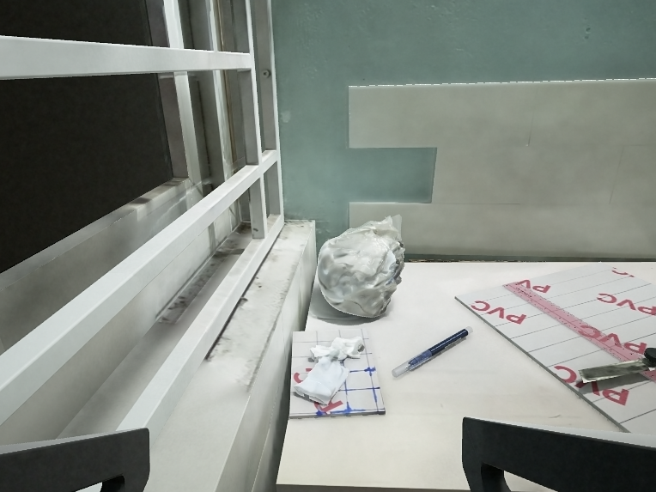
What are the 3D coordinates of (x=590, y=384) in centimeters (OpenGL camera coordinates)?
(29.0, -15.3, -46.5)

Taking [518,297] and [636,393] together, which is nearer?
[636,393]

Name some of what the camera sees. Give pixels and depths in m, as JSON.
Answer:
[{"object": "crumpled tissue", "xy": [352, 347], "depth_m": 0.521}, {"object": "pink plastic ruler", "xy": [603, 341], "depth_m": 0.530}, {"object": "white cloth", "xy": [313, 389], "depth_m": 0.457}, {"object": "small white grid board", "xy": [361, 397], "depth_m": 0.458}]

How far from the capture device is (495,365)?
1.659ft

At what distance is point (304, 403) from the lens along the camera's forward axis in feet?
1.486

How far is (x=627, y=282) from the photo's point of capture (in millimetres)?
670

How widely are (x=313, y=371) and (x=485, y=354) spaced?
217mm

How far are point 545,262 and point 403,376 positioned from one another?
1.444 feet

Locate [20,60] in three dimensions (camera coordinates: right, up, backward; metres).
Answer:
(-0.145, 0.087, -0.198)

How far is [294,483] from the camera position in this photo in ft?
1.217

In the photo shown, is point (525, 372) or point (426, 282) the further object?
point (426, 282)

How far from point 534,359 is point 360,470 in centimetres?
26.4

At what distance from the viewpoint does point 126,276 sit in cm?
29.4

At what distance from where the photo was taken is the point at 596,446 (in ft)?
0.208

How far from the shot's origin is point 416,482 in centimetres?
36.8

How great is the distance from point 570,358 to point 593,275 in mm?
255

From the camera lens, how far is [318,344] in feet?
1.794

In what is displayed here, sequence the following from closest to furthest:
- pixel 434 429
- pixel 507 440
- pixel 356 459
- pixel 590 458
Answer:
pixel 590 458, pixel 507 440, pixel 356 459, pixel 434 429
